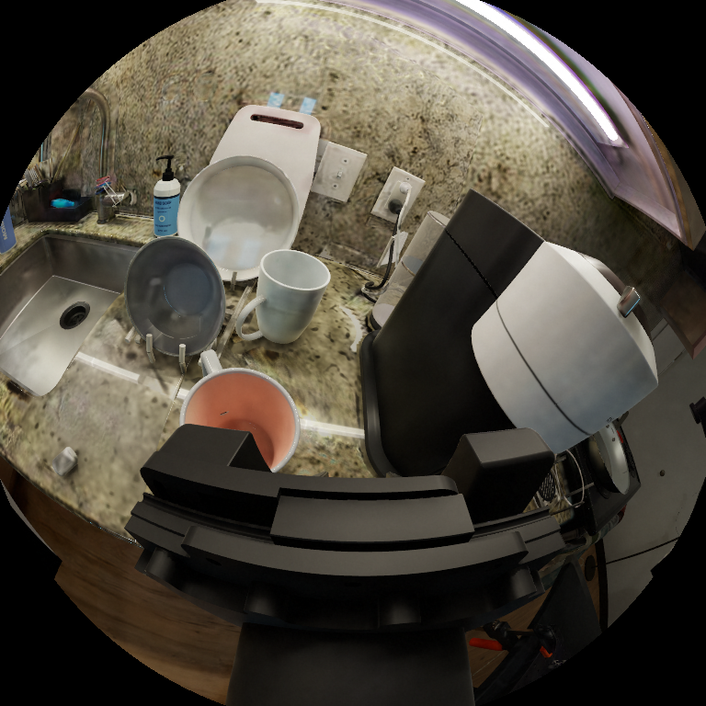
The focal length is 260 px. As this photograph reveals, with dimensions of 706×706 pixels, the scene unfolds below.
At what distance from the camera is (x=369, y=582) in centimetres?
2.4

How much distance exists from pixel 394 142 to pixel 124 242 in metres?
0.615

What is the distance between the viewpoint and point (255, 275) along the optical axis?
0.401 m

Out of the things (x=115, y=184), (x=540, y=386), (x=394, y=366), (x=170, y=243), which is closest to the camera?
(x=540, y=386)

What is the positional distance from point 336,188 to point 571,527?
905 mm

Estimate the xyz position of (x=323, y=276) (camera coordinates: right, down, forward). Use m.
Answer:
(-0.041, -0.106, 0.344)

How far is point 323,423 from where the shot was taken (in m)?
0.318

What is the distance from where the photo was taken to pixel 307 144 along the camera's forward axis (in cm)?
36.5

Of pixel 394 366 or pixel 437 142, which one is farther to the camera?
pixel 437 142

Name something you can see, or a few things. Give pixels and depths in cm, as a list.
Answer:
- white mug (280, 297): 29.3 cm
- blue soap bottle (166, 199): 35.9 cm
- dish (186, 284): 27.3 cm

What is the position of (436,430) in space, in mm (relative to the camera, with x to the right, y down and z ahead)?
(79, 74, 230)

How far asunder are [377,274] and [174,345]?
486mm

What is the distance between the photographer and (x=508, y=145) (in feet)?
1.142

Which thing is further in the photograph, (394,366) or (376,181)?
(376,181)

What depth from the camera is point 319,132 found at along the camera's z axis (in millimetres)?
354

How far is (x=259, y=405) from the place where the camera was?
24.7 cm

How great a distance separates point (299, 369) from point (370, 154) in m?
0.427

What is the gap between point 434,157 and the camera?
15.65 inches
